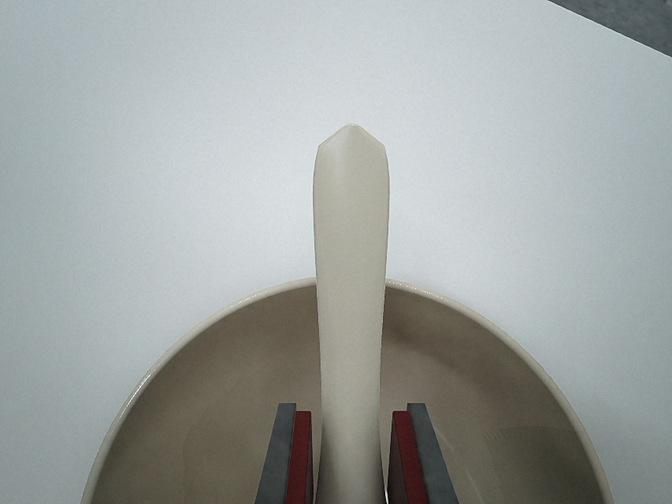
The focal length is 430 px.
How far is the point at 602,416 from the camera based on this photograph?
18.7cm

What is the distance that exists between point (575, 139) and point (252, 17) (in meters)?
0.186

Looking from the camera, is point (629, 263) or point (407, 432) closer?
point (407, 432)

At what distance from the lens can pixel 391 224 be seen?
0.683 feet

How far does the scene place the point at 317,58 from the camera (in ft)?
0.760

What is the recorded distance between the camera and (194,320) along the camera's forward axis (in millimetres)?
196

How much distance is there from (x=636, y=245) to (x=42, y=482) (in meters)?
0.287

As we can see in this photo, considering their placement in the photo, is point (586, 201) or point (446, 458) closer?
point (446, 458)

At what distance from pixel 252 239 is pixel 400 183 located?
0.078m

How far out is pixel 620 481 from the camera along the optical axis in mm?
180

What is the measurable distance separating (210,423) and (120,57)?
0.196 m

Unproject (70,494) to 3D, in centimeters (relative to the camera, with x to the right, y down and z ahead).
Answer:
(-11.1, 10.1, 17.8)

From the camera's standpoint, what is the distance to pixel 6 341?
193 millimetres

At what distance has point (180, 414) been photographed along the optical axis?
152mm

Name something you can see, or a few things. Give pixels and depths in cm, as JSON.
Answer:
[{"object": "beige spoon", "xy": [345, 223], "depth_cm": 8.2}]

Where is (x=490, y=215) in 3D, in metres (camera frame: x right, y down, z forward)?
(0.076, -0.018, 0.210)

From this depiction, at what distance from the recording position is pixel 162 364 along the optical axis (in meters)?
0.128

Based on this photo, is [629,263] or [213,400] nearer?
[213,400]
